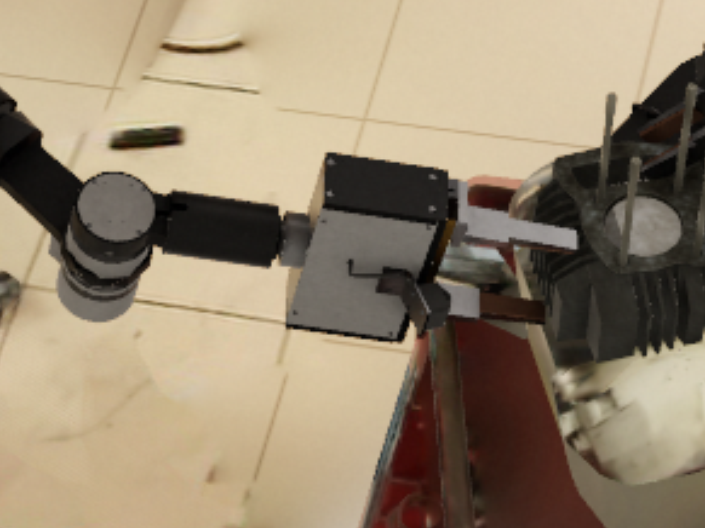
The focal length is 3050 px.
Seen from the camera, the spot at pixel (x=589, y=429) lies at a depth of 2.07 m.
The z-distance from the camera to the spot at pixel (x=476, y=250) is 2.17 m.
The spot at pixel (x=422, y=396) appears at a camera distance of 2.22 m.
From where the picture was taken, the spot at pixel (x=345, y=224) is about 1.99 m away.
In camera coordinates, the spot at pixel (x=485, y=456) has a depth of 2.18 m.
The depth of the spot at pixel (x=437, y=425) is 2.16 m.
The spot at pixel (x=645, y=231) lies at roughly 2.06 m from the camera.
